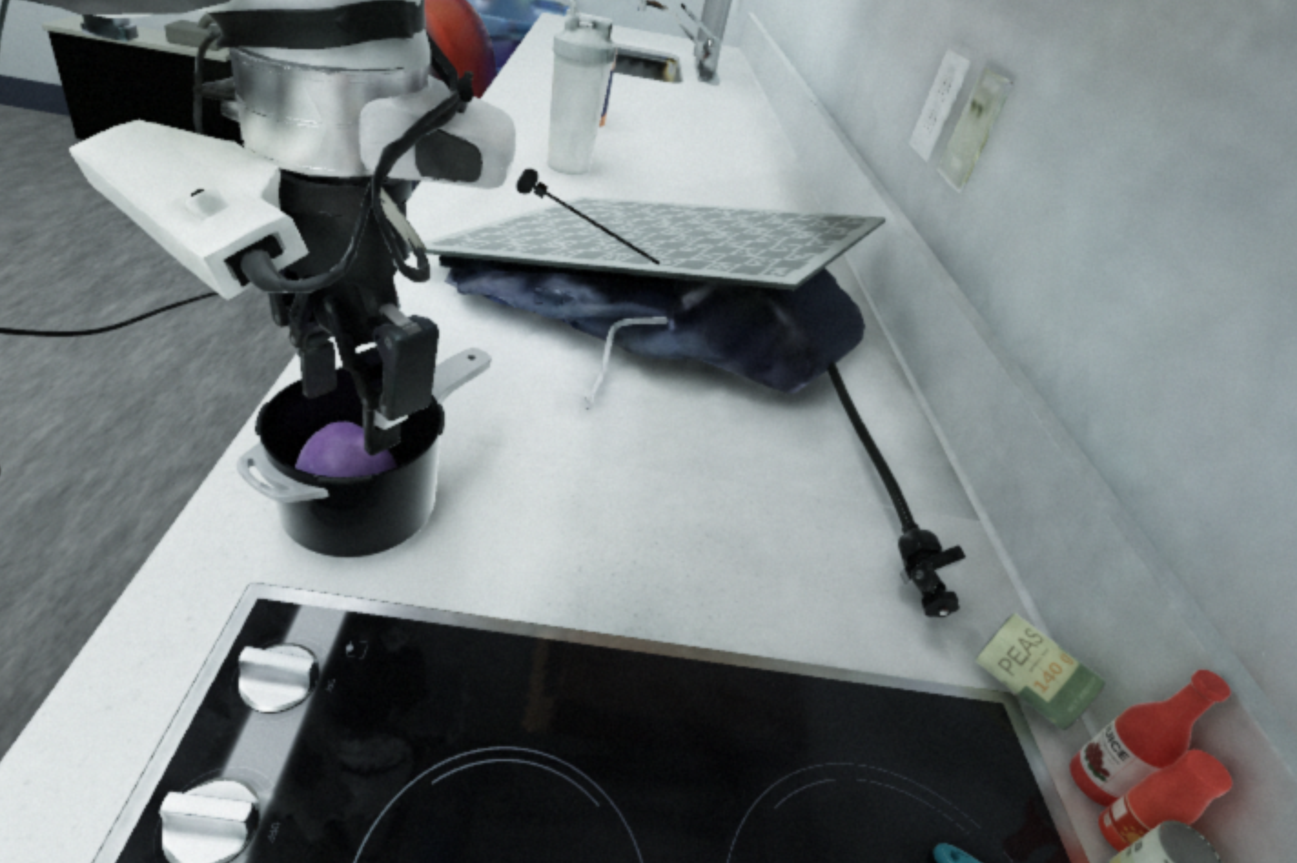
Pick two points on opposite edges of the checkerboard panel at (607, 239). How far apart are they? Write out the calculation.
Actual size ≈ 42.0 cm
Edge pixels: (462, 229), (839, 255)
Size in pixels = √((839 − 462)² + (255 − 229)²) = 378 px
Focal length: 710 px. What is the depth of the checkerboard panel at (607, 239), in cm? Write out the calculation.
Distance from the camera = focal length × actual size ÷ size in pixels = 710 × 42.0 ÷ 378 = 78.9 cm
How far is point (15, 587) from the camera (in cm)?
136.2
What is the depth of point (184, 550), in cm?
46.1
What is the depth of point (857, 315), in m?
0.815
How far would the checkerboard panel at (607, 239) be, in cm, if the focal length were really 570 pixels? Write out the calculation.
Distance from the camera = focal length × actual size ÷ size in pixels = 570 × 42.0 ÷ 378 = 63.3 cm
